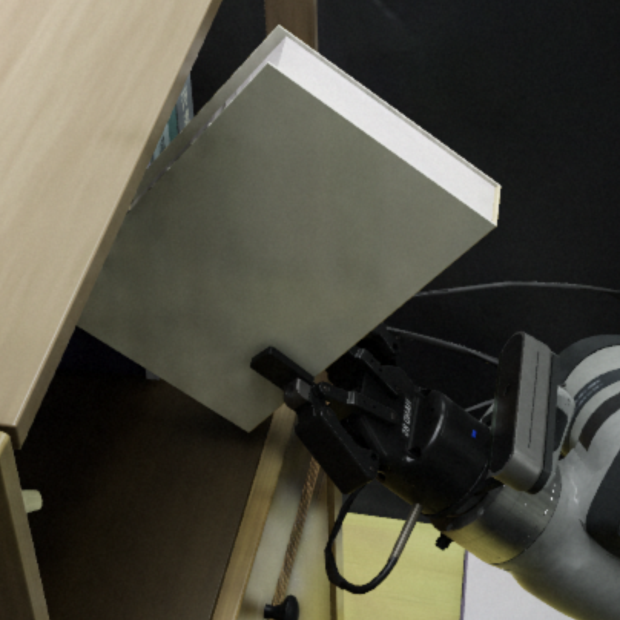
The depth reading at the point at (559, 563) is one thousand one hundred forty-five millimetres.
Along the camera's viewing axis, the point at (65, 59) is eight hundred eight millimetres out.
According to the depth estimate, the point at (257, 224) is nine hundred ninety millimetres from the camera.
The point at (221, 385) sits one thousand ninety-nine millimetres from the camera.
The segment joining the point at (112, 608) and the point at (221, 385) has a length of one hundred sixty-three millimetres.
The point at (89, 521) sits one thousand ninety-one millimetres from the camera.
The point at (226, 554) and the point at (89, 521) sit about ninety-six millimetres from each other.
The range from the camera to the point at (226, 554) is one thousand sixty-seven millimetres.
